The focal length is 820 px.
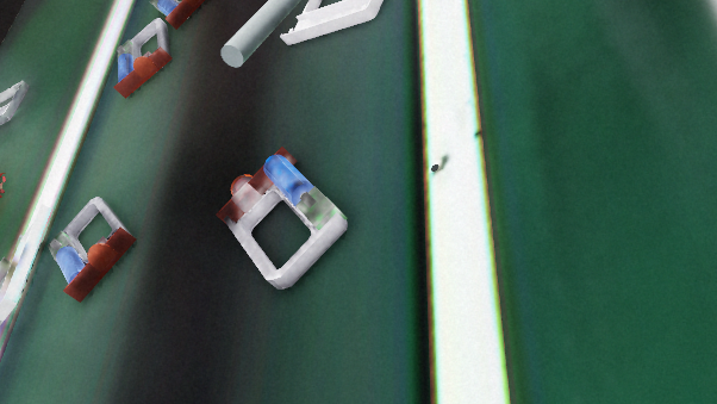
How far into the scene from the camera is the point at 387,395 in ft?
1.31

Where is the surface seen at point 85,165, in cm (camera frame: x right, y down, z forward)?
(-27.0, -3.6, 80.2)

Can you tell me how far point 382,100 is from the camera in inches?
21.80

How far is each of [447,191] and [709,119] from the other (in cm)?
13.9

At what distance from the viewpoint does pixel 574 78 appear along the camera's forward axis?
0.45 m

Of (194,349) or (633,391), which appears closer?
(633,391)

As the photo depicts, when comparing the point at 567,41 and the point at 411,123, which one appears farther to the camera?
the point at 411,123

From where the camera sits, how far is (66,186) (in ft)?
2.61

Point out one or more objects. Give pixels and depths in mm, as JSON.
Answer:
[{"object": "frame assembly", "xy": [167, 7], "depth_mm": 869}, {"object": "grey blue red assembly", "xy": [132, 68], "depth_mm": 846}, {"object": "white conveyor rail", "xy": [456, 232], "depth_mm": 431}]

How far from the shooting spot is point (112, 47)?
0.96m

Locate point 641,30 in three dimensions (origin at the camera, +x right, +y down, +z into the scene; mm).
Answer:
(151, -92, 440)

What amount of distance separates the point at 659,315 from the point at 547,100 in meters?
0.16

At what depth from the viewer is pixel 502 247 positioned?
1.336 feet

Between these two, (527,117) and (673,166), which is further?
(527,117)

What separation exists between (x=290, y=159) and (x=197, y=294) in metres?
0.11

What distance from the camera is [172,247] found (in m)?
0.61

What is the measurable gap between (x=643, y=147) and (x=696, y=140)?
2.4 centimetres

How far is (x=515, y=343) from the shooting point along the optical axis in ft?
1.21
